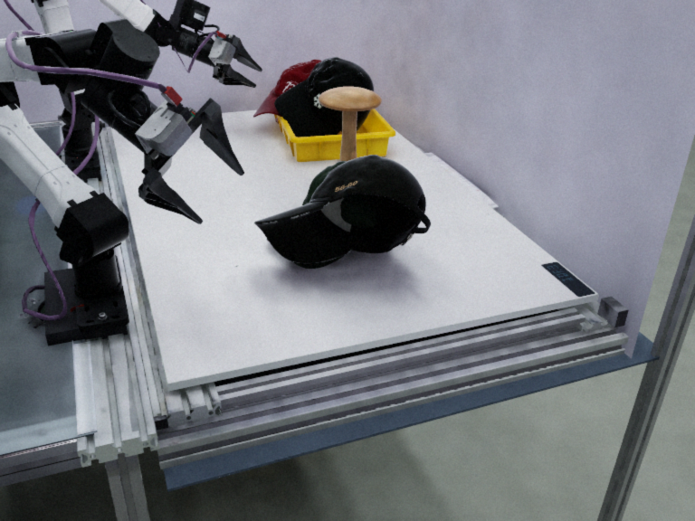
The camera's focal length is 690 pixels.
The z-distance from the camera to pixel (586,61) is 1.09 metres.
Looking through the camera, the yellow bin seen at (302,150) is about 1.57 metres away.
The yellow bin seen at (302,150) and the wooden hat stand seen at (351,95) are 0.31 metres apart.
